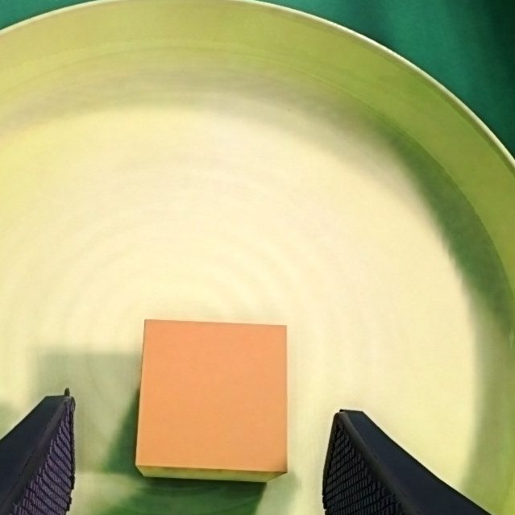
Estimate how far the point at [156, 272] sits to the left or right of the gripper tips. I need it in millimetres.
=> About 12 millimetres left.
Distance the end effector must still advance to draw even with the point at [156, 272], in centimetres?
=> About 4.8 centimetres, forward only.
